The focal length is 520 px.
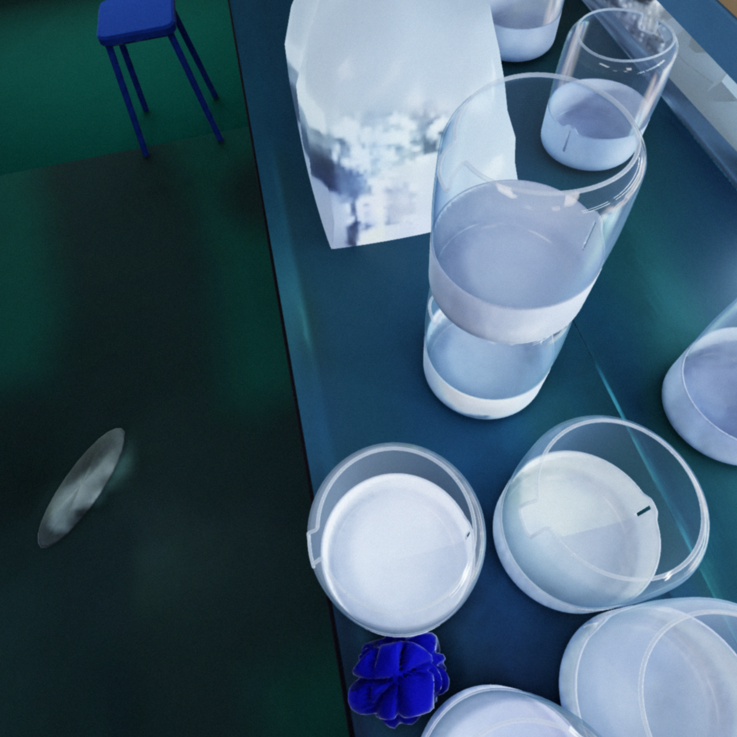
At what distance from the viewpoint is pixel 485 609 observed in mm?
610

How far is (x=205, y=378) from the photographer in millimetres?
1647

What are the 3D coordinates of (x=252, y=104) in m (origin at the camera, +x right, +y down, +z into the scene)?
(-0.249, -0.568, 1.113)

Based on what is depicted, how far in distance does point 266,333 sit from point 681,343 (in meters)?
1.248

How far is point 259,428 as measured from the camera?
1.551m

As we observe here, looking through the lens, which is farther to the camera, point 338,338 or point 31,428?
point 31,428

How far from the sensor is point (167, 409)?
160.1 centimetres

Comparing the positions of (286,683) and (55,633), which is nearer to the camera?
(286,683)

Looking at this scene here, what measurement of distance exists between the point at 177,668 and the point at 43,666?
1.122 ft

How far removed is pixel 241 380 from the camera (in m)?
1.635

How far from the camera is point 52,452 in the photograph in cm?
155.4

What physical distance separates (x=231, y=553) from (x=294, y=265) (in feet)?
2.845

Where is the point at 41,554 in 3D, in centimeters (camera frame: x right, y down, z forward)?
(-89.6, 50.9, 140.9)

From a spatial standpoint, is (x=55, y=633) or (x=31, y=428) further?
(x=31, y=428)

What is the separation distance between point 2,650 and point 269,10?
5.723 ft

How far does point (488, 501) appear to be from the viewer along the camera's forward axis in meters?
0.671

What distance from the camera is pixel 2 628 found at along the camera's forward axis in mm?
1323
